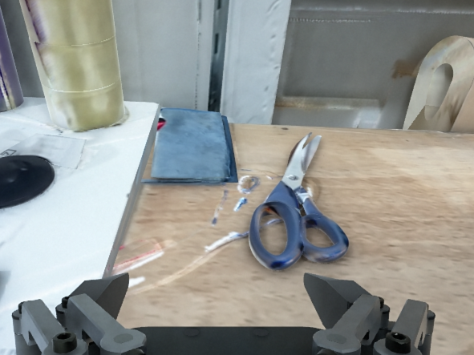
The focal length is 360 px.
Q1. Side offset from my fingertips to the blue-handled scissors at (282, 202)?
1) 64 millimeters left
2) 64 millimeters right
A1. 2

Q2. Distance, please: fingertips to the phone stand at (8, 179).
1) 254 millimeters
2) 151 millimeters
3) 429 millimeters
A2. 1

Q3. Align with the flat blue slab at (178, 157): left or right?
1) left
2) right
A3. 1

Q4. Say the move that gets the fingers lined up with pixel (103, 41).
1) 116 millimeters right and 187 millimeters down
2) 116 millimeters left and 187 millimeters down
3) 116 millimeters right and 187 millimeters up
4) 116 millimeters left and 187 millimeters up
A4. 4

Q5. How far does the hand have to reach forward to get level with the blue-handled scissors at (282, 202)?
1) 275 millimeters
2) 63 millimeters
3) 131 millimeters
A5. 3

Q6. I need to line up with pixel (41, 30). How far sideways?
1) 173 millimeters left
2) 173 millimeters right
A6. 1

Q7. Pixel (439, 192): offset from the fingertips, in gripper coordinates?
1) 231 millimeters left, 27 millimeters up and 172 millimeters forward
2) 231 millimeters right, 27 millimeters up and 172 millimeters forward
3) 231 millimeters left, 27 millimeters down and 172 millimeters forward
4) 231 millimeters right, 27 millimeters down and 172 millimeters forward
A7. 2

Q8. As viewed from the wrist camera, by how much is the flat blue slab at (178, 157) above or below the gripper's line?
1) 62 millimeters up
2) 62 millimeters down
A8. 1

